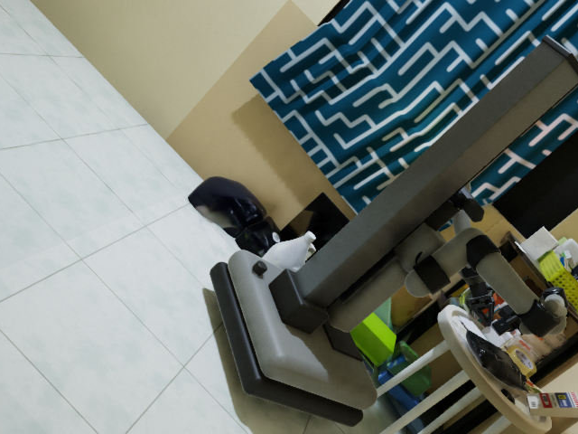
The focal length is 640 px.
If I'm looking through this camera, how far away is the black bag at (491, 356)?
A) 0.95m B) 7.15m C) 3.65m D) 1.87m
D) 1.87m
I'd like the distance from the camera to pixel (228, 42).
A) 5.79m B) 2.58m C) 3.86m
B) 2.58m
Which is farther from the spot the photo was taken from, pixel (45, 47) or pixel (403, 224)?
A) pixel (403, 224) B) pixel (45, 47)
B) pixel (45, 47)
